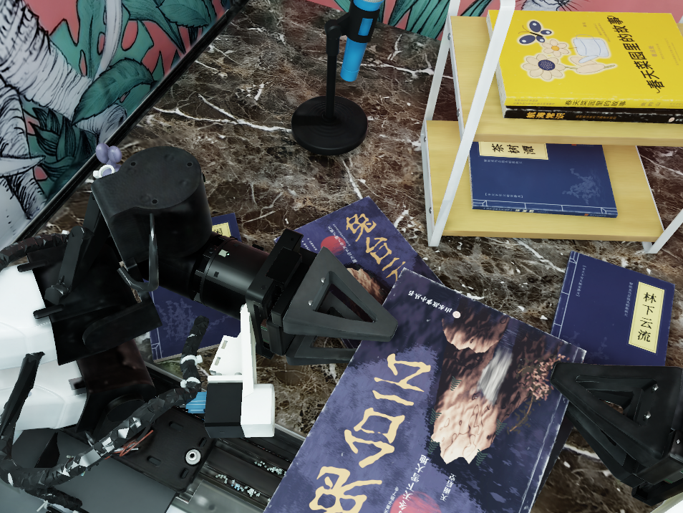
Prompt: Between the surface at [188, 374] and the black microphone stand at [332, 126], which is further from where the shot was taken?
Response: the black microphone stand at [332, 126]

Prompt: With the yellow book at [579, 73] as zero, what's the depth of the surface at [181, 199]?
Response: -24.0 cm

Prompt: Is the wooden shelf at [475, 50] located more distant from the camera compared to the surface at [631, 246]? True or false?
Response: false

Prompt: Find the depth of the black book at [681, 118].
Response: 63.2 cm

